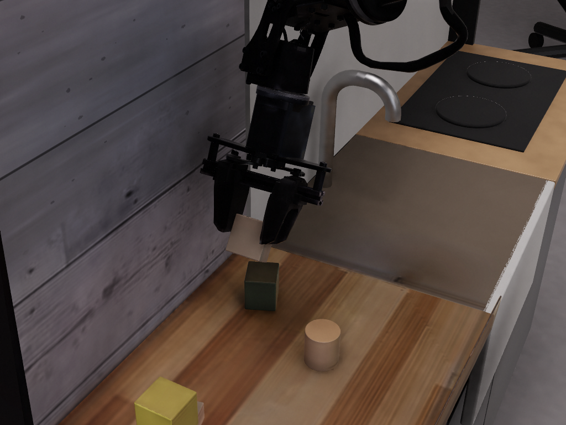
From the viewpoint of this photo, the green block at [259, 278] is twenty-seven inches away.
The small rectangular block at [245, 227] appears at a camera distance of twenty-three inches.
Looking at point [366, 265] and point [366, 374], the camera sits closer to point [366, 374].
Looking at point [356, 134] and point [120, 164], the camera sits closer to point [120, 164].
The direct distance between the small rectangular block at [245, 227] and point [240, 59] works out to six inches.
